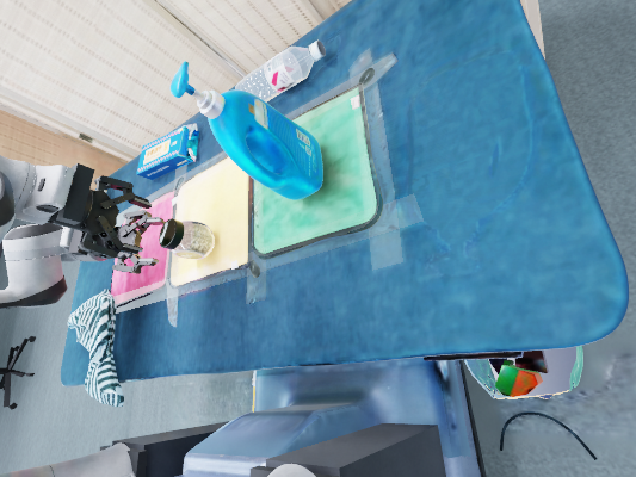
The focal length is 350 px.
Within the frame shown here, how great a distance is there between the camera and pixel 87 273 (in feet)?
3.804

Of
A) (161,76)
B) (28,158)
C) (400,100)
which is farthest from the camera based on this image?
(28,158)

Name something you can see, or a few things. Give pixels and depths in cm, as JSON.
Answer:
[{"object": "clear plastic water bottle", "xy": [282, 79], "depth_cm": 72.8}, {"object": "yellow mat", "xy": [240, 196], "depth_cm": 77.4}, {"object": "glass jar", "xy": [192, 237], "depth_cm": 72.3}, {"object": "green mat", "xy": [362, 134], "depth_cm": 61.3}, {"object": "blue pump bottle", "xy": [265, 134], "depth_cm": 52.5}]

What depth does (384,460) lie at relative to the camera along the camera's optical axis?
23.22 inches

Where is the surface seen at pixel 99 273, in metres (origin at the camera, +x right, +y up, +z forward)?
(-0.709, -0.114, 1.104)

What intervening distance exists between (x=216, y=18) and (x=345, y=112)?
737mm

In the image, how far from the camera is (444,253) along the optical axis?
48.1 cm

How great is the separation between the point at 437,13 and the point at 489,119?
0.243 meters

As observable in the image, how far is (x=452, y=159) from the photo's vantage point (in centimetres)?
51.1

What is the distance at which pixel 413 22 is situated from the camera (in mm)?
623

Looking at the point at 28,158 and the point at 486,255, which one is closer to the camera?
the point at 486,255

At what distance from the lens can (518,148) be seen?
462mm

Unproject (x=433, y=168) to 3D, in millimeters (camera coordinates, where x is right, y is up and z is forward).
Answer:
(172, 105, 524)

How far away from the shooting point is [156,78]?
1.199 m

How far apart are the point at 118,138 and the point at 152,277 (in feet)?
2.082

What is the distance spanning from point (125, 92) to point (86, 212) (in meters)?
0.801

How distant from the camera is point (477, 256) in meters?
0.455
